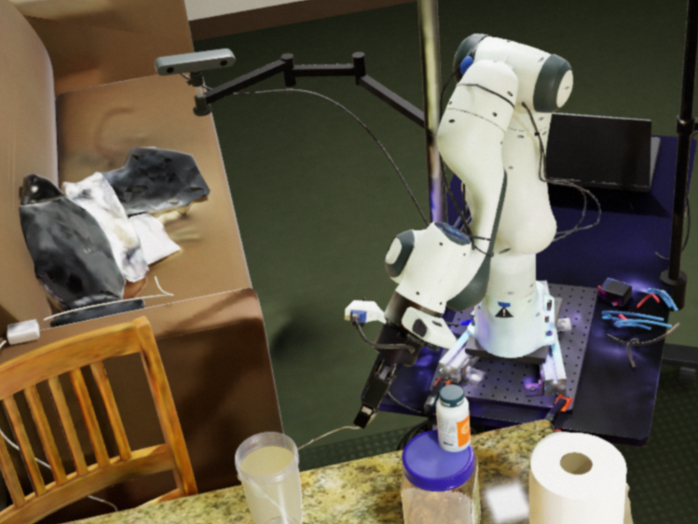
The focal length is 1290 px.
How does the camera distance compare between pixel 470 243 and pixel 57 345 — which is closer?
pixel 470 243

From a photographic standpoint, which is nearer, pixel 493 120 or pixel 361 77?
pixel 493 120

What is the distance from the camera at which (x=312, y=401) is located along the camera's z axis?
12.552 feet

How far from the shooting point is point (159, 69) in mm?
2715

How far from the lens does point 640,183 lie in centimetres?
321.5

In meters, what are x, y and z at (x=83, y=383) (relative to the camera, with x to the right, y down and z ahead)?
(-0.524, 0.240, 2.543)

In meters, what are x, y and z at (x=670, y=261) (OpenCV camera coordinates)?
(0.726, -0.001, 2.904)

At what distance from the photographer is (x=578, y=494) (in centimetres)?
177.8

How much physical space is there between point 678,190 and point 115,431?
51.15 inches

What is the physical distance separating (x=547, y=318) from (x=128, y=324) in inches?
34.14

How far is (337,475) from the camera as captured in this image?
2.24 m

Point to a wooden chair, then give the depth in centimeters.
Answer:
[139, 337], 252.8 centimeters

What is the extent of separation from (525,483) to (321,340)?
1.91 m

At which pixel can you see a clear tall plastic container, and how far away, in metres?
(264, 460), 2.100 metres

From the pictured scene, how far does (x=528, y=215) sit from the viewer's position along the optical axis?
2.42m

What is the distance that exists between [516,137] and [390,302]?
1.573 ft

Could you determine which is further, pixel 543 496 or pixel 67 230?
pixel 67 230

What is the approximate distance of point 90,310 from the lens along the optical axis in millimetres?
3202

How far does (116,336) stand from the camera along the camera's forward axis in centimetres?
251.7
